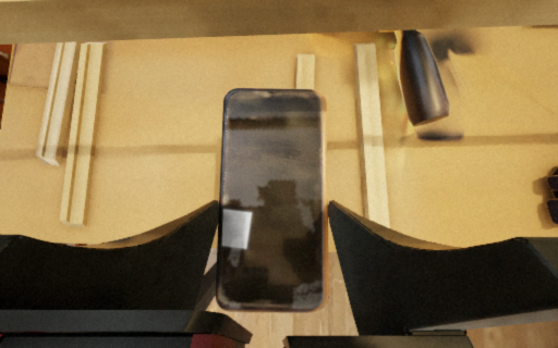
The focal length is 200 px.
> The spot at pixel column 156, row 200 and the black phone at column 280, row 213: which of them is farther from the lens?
the spot at pixel column 156, row 200
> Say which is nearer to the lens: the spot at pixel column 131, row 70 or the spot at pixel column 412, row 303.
the spot at pixel column 412, row 303
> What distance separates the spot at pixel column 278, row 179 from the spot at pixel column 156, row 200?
about 0.168 m
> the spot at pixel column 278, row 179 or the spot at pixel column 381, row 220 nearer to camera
the spot at pixel column 278, row 179
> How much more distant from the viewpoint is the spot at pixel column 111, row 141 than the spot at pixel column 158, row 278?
about 0.160 m
